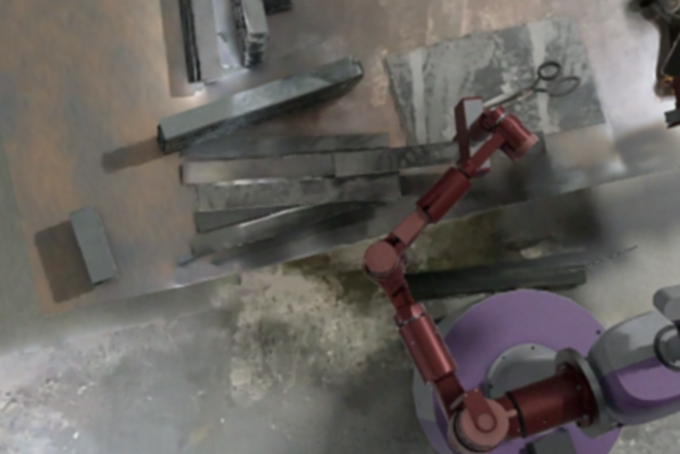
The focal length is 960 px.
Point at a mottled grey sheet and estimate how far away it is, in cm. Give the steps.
Position in the image: (412, 81)
Opposite edges: (398, 107), (589, 67)
Span in the image = sqrt((589 - 398)^2 + (107 - 67)^2) = 195 px
True span ≈ 49.2 cm
Distance from the camera = focal length * true span / span in the image = 960 * 49.2 / 195 = 242.2 cm
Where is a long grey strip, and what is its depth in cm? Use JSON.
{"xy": [349, 163], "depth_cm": 220.8}
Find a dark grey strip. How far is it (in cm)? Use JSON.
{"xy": [237, 168], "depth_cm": 229.7}
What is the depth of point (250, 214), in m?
2.287
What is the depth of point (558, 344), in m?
2.682
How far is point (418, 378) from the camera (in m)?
2.823
